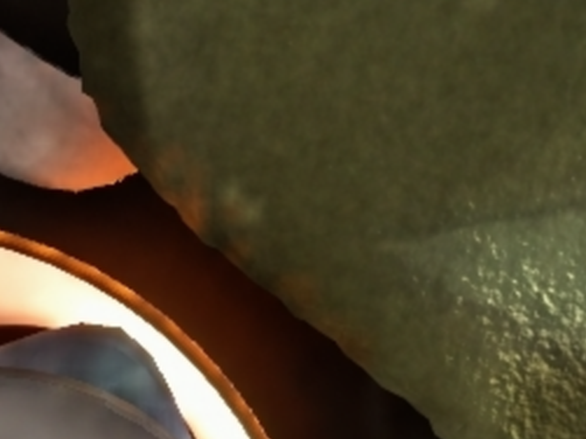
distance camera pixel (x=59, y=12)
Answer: 8.0 inches
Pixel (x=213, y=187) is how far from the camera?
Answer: 6.2 inches
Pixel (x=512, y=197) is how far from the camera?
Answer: 6.0 inches
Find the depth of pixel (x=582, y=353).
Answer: 6.3 inches
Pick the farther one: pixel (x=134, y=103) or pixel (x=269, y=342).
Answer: pixel (x=269, y=342)
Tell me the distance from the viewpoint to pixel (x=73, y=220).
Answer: 7.9 inches
